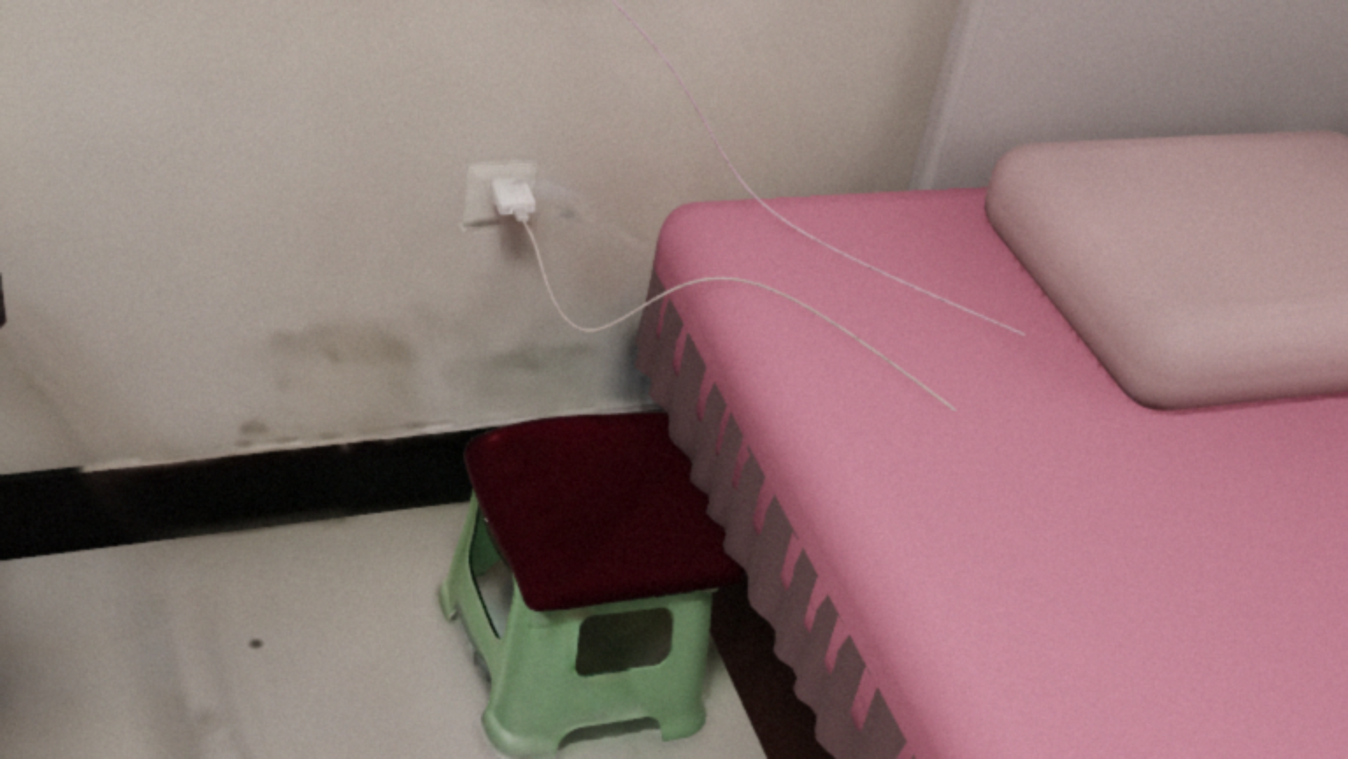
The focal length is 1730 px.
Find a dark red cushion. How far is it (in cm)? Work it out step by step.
Location: (592, 485)
Endpoints: (488, 523), (705, 492)
Span in pixels = √((705 - 488)² + (523 - 492)²) = 219 px
Physical span ≈ 26.1 cm
Depth = focal length × physical span / span in pixels = 1730 × 26.1 / 219 = 206.2 cm
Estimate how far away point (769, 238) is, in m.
2.082
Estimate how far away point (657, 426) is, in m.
2.133
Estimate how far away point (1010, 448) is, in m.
1.833
